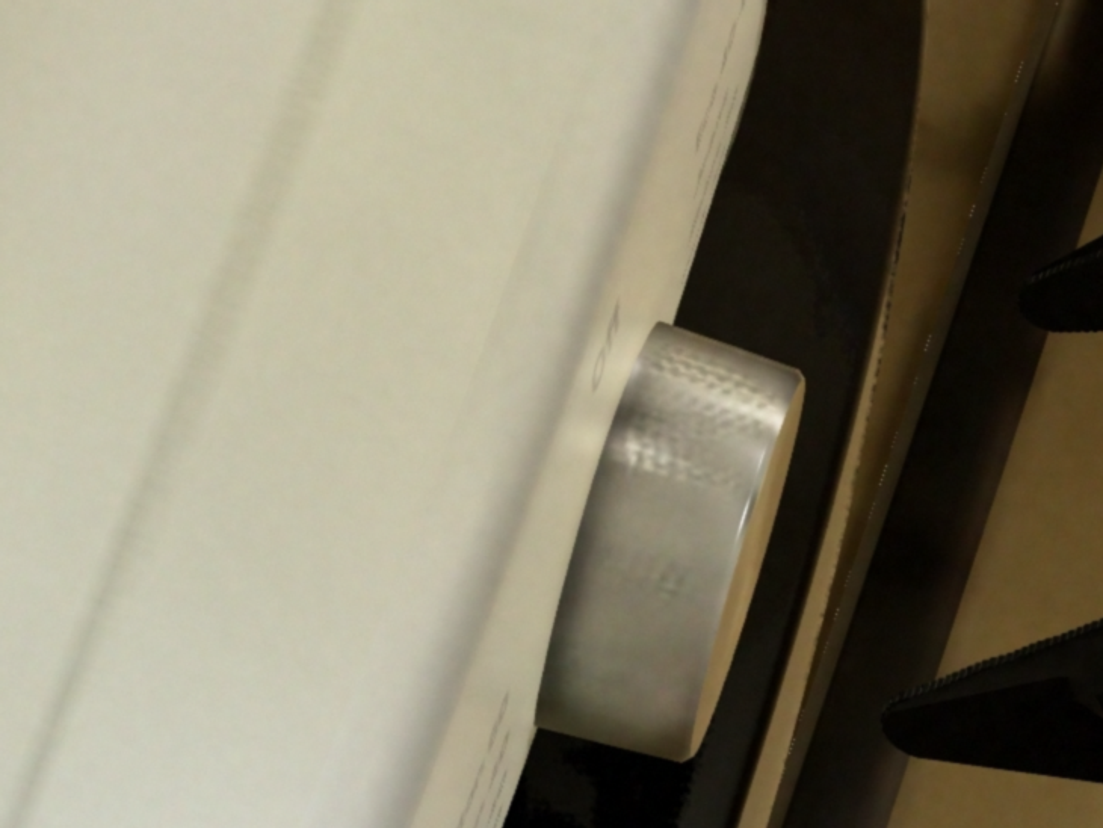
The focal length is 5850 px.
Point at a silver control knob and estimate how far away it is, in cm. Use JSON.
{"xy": [680, 440], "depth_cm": 72.2}
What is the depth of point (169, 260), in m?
0.670
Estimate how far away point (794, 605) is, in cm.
84.4
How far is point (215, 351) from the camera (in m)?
0.667
